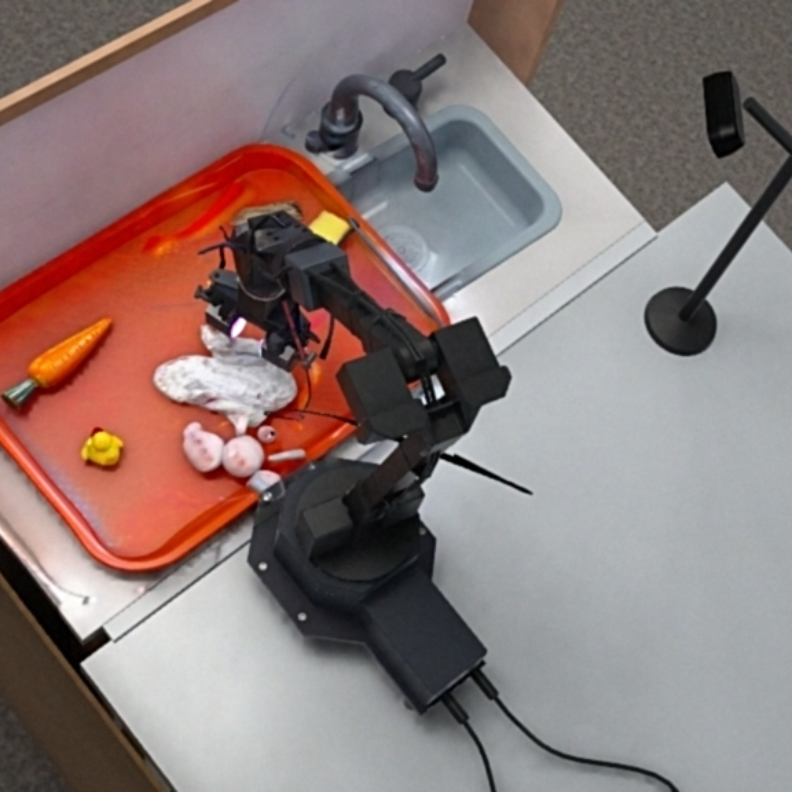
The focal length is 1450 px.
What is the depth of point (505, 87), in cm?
158.3
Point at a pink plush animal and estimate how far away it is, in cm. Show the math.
Location: (246, 457)
Edge pixels: (184, 438), (276, 473)
Size in the image = √((276 − 184)² + (473 − 438)²) = 98 px
Physical size ≈ 8.6 cm
Depth = focal length × physical size / size in the image = 1450 × 8.6 / 98 = 127.2 cm
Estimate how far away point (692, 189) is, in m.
2.53
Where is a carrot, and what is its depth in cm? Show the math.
Location: (76, 347)
Edge pixels: (3, 401), (108, 327)
Size in the image = √((108 − 3)² + (401 − 327)²) = 128 px
Physical size ≈ 11.6 cm
Depth = focal length × physical size / size in the image = 1450 × 11.6 / 128 = 131.4 cm
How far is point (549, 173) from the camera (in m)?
1.55
